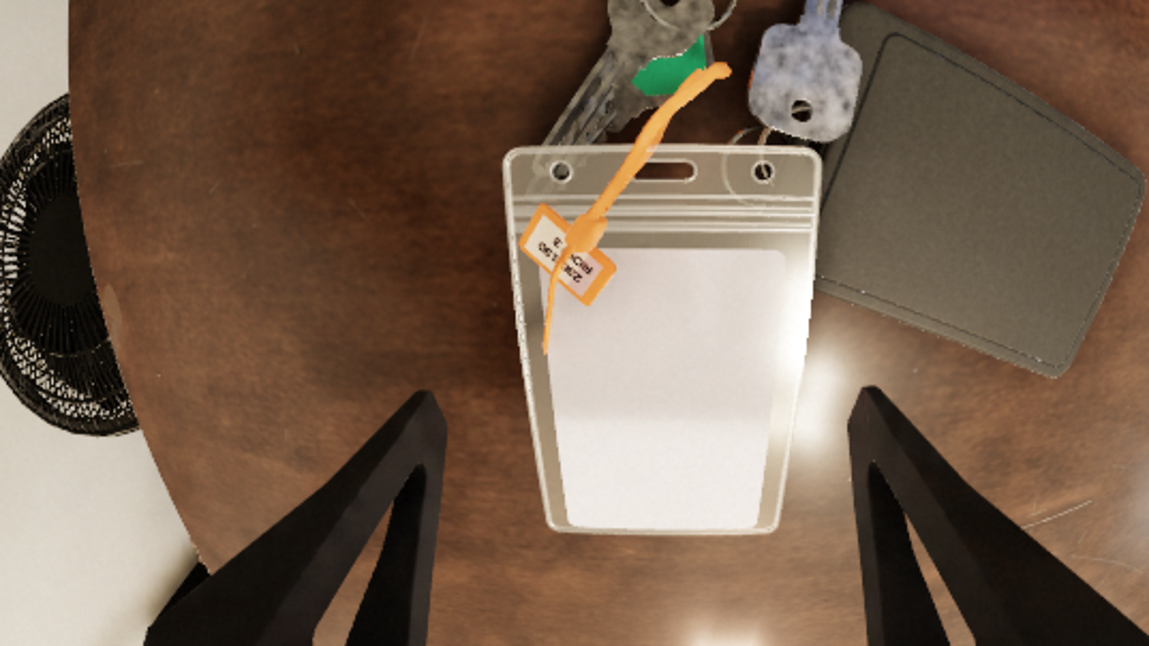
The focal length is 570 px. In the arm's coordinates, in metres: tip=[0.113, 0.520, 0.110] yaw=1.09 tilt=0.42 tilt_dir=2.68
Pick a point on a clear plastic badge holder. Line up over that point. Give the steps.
Clear plastic badge holder: pixel (634, 413)
Going straight down, the gripper lands at: (645, 369)
Error right in the image ≈ -0.003 m
Error up in the image ≈ -0.013 m
Image right, in the arm's axes = (cos(yaw), sin(yaw)) = (cos(1.09), sin(1.09)) = (0.462, 0.887)
Image up, in the arm's axes = (-sin(yaw), cos(yaw)) = (-0.887, 0.462)
Move = error right × image right + error up × image up = -0.003 × (0.462, 0.887) + (-0.013) × (-0.887, 0.462) = (0.010, -0.009) m
Goal = tip + move = (0.113, 0.520) + (0.010, -0.009) = (0.123, 0.511) m
Length of the move = √(0.010² + (-0.009)²) = 0.013 m
Already lined up (within 0.02 m)? 0.013 < 0.02, so yes
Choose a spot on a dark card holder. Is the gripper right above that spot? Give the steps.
Dark card holder: pixel (996, 214)
Going straight down, the gripper lands at: (645, 369)
Error right in the image ≈ 0.084 m
Error up in the image ≈ 0.038 m
Image right, in the arm's axes = (cos(yaw), sin(yaw)) = (cos(1.09), sin(1.09)) = (0.462, 0.887)
Image up, in the arm's axes = (-sin(yaw), cos(yaw)) = (-0.887, 0.462)
Move = error right × image right + error up × image up = 0.084 × (0.462, 0.887) + 0.038 × (-0.887, 0.462) = (0.005, 0.092) m
Goal = tip + move = (0.113, 0.520) + (0.005, 0.092) = (0.118, 0.612) m
Length of the move = √(0.005² + 0.092²) = 0.092 m
Lined up (within 0.02 m)? 0.092 ≥ 0.02, so no
